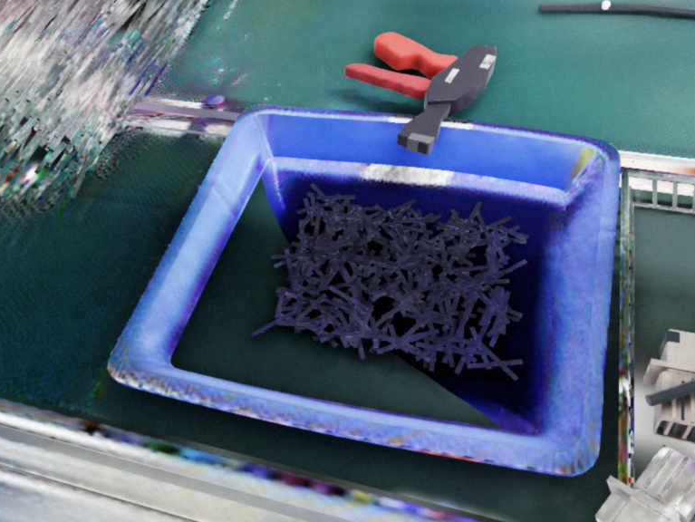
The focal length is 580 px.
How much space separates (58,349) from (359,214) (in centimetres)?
29.9

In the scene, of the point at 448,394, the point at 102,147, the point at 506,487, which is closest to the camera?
the point at 506,487

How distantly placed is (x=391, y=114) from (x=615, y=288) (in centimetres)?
25.3

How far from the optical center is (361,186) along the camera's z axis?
0.57 m

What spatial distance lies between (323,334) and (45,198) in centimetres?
34.3

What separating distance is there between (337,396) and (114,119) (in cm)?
39.6

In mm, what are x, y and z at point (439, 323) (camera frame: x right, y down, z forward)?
(76, 52, 485)

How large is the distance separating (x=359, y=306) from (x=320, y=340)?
4.4 cm

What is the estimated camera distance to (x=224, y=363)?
490mm

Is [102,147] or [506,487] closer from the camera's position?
[506,487]

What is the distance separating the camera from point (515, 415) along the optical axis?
0.45 meters

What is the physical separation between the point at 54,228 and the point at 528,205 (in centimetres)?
46.3

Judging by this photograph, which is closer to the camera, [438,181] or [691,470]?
[691,470]

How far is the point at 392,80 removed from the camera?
1.966ft

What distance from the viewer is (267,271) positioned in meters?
0.54

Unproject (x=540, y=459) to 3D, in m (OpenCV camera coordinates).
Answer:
(0.131, 0.135, 0.399)

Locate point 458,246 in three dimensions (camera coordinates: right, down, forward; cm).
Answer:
(9.8, -1.3, 52.3)

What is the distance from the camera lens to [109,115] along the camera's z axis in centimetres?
62.4

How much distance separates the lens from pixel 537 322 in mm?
488

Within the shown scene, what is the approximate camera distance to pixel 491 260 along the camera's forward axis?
0.51 m

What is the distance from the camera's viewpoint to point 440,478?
16.96 inches

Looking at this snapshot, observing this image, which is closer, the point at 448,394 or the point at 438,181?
the point at 448,394

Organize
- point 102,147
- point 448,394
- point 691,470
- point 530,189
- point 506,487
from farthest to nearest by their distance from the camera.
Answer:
point 102,147, point 530,189, point 448,394, point 506,487, point 691,470
